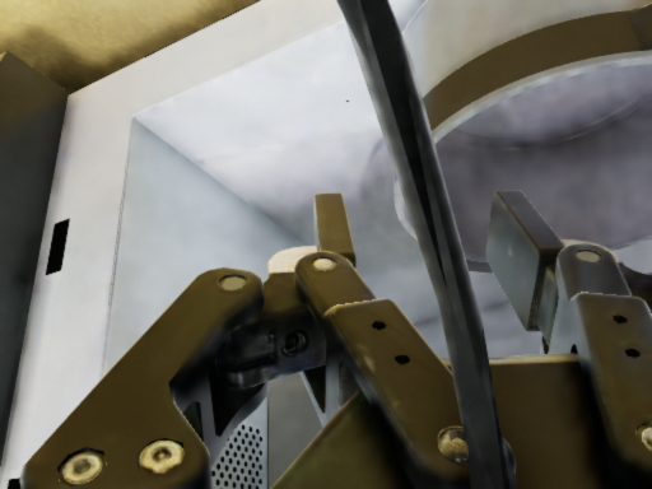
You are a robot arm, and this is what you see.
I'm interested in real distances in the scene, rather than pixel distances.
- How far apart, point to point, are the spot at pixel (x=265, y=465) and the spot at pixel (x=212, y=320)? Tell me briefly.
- Roughly 0.201 m.
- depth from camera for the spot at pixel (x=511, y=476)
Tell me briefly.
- The depth is 0.065 m.
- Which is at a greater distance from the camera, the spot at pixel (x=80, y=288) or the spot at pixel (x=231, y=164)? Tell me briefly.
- The spot at pixel (x=231, y=164) sits farther back.
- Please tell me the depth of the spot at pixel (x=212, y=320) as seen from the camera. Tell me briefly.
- It's roughly 0.112 m from the lens.
